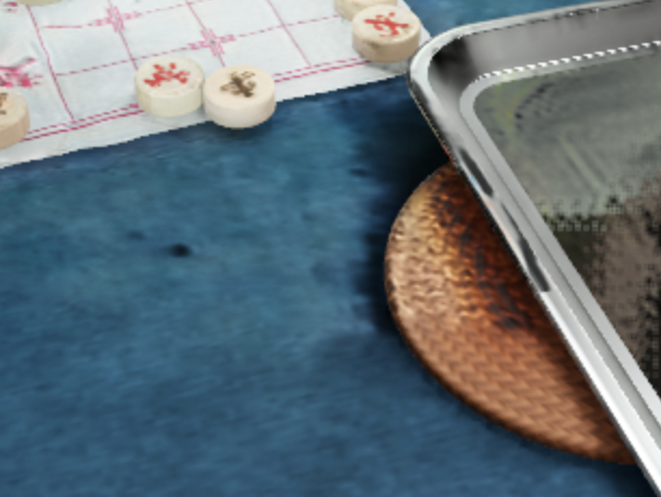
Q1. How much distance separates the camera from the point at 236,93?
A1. The z-distance from the camera to the point at 236,93 is 52.7 cm.

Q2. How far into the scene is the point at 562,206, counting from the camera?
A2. The camera sees the point at 562,206 at a depth of 49.1 cm.

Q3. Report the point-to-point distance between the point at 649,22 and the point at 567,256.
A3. The segment joining the point at 649,22 and the point at 567,256 has a length of 12.4 cm.

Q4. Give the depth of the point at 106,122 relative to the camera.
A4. The photo places the point at 106,122 at a depth of 53.4 cm.

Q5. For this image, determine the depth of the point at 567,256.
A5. The point at 567,256 appears at a camera distance of 47.4 cm.

